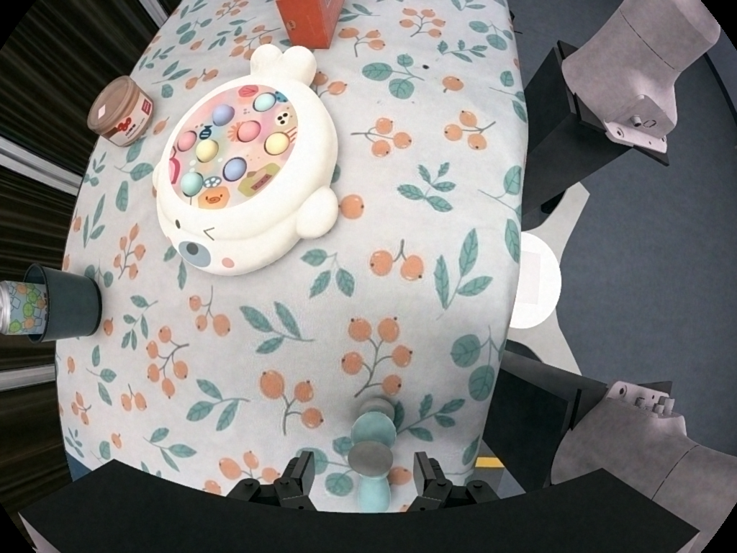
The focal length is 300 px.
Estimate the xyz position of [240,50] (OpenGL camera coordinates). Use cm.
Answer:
(-17.7, 31.2, -30.1)

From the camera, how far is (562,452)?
24.1cm

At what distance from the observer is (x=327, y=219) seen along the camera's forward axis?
259 millimetres

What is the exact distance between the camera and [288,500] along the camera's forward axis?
0.105m

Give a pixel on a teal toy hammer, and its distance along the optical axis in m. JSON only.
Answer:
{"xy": [375, 455], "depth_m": 0.184}

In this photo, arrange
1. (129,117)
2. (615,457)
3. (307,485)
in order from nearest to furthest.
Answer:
(307,485) → (615,457) → (129,117)

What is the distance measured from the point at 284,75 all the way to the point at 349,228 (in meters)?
0.178

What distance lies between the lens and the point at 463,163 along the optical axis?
0.281 metres

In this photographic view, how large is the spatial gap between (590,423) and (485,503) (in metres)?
0.326

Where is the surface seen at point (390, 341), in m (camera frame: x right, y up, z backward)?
(0.020, -0.059, -0.265)

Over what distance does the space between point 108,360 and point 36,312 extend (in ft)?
0.392

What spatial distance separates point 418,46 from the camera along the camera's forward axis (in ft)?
0.971

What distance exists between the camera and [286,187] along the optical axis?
23.4 cm

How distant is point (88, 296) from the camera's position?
249 millimetres

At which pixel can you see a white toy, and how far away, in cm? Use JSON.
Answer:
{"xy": [255, 134], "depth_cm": 23.5}

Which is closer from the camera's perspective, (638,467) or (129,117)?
(638,467)

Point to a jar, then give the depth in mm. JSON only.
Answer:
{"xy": [122, 129], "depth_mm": 257}

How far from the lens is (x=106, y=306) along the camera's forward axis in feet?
0.895

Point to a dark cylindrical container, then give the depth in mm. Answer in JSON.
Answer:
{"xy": [70, 316], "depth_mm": 215}

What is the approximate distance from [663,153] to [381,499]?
605mm

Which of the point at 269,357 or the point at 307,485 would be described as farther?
the point at 269,357
